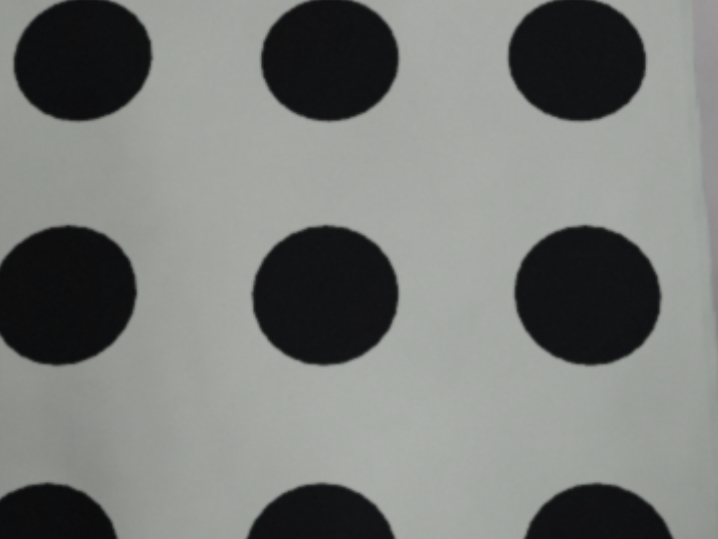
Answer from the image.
<question>Which lies at the greater depth: point (13, 445) or point (714, 135)?</question>
<answer>Point (714, 135)</answer>
<question>Distance of point (431, 361) from the lens in inches? No need to be exact.</question>
<answer>3 inches</answer>
<question>For this image, determine the depth of point (467, 212). Use inches. No need to be exact.</question>
<answer>4 inches</answer>
<question>How far does point (642, 481) lie from the point of view of this shot in inches? No need to be exact.</question>
<answer>3 inches</answer>
<question>the depth at point (391, 236) in inches? No need to be exact.</question>
<answer>4 inches</answer>
